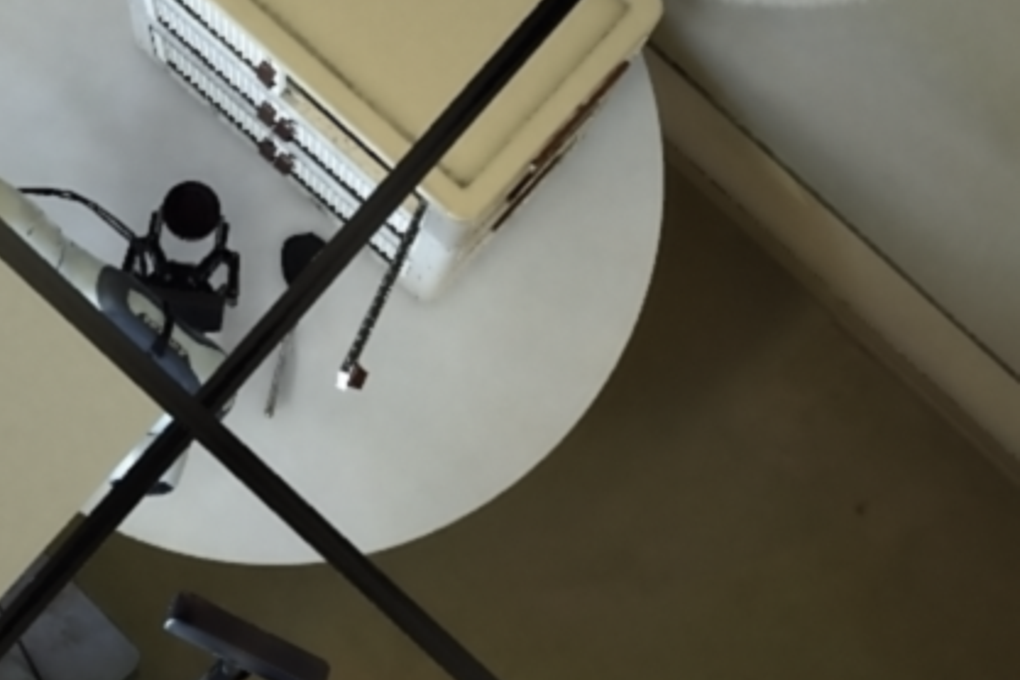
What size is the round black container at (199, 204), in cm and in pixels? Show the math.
Physical span: about 6.6 cm
Edge pixels: (190, 181), (190, 239)
Apparent span = 239 - 181 = 58 px
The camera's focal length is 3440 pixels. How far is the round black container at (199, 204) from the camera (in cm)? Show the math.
Distance from the camera = focal length * physical span / apparent span = 3440 * 6.6 / 58 = 391.4 cm
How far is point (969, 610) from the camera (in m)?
4.753
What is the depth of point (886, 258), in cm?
422.6
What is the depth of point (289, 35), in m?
3.243
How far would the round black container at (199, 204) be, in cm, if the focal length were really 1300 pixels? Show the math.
Distance from the camera = focal length * physical span / apparent span = 1300 * 6.6 / 58 = 147.9 cm
